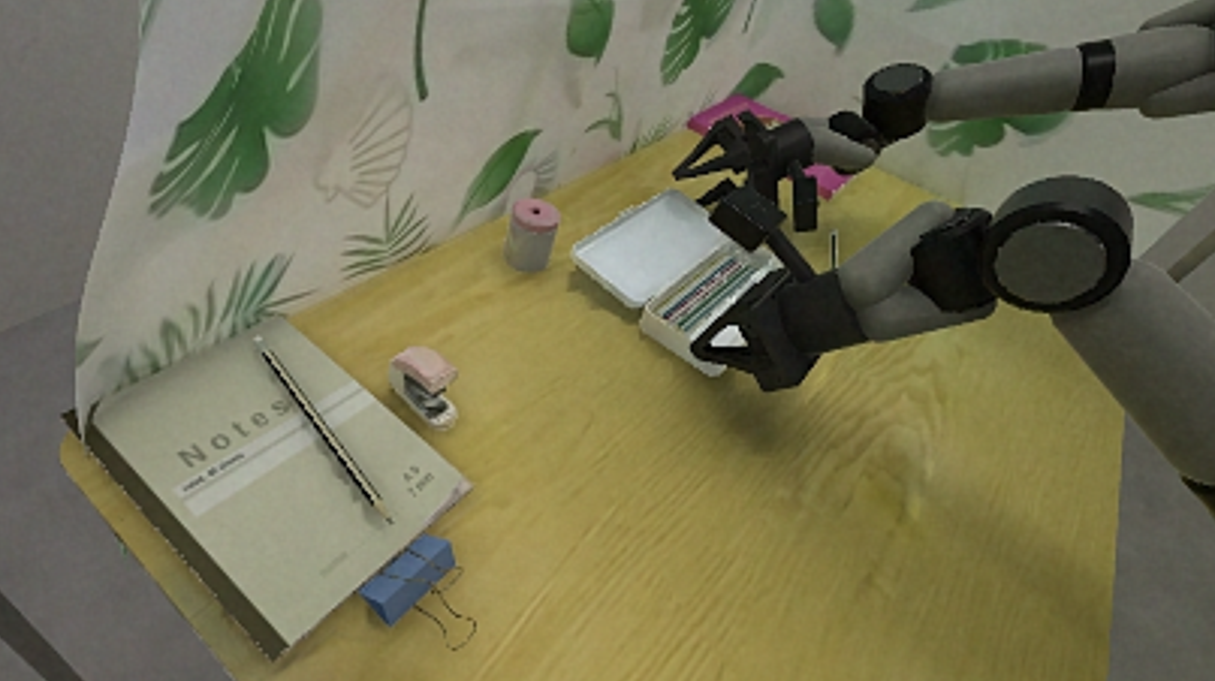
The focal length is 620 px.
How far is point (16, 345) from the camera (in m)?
1.306
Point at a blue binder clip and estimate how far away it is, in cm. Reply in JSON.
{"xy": [390, 598], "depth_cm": 34.0}
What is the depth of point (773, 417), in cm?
52.6
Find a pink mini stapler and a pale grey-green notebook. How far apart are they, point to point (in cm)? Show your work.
Pink mini stapler: at (417, 369), depth ≈ 42.9 cm
Pale grey-green notebook: at (212, 456), depth ≈ 39.7 cm
Difference in the image plane ≈ 13.7 cm
Depth difference = 42.9 - 39.7 = 3.2 cm
Straight-line distance = √(difference in the image plane² + depth difference²) = √(13.7² + 3.2²) = 14.1 cm
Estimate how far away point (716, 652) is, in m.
0.374
